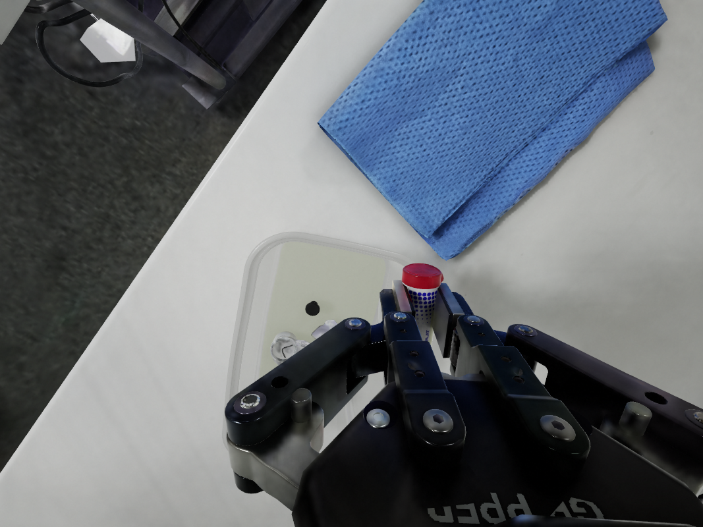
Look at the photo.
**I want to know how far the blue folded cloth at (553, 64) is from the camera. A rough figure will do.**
About 20 cm.

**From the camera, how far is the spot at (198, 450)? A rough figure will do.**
About 28 cm.

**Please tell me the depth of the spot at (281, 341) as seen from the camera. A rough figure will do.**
About 24 cm.

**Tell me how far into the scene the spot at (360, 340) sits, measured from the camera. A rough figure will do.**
About 11 cm.

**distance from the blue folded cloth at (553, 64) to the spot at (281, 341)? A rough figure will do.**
About 26 cm.

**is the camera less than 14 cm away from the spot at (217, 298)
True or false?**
False.

